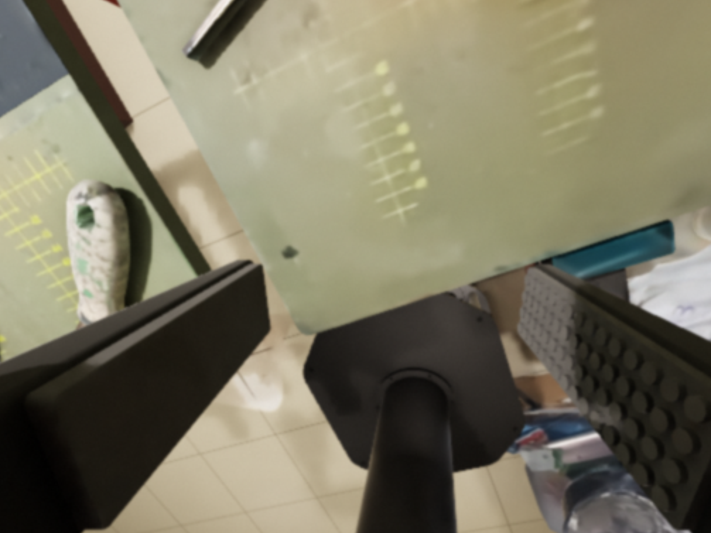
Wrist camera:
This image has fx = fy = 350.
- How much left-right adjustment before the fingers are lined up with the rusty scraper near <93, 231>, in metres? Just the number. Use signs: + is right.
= -0.176
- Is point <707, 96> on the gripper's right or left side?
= right
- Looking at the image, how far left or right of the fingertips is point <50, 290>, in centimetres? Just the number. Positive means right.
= -24.9
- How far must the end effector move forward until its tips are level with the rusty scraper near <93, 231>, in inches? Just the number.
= 4.0
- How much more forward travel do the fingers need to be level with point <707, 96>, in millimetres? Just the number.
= 91
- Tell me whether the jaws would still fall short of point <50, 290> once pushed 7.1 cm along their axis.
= yes
